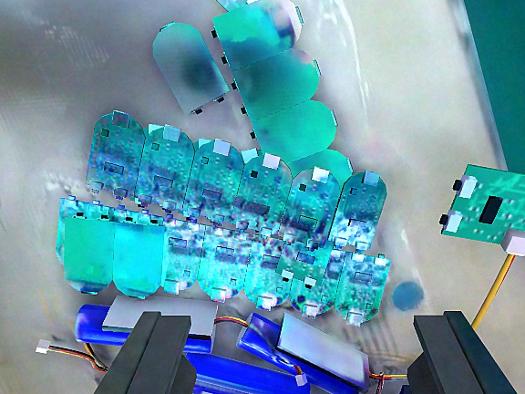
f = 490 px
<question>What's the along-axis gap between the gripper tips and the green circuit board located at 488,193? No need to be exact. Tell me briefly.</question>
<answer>That'd be 3 centimeters.</answer>
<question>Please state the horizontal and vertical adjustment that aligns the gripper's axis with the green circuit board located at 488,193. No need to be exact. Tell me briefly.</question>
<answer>It's 6 centimeters right and 3 centimeters up.</answer>
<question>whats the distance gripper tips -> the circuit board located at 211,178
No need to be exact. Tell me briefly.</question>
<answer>Around 13 centimeters, I'd say.</answer>
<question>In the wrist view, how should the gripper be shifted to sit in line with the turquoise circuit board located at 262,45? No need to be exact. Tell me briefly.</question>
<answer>Shift 2 centimeters left and 6 centimeters up.</answer>
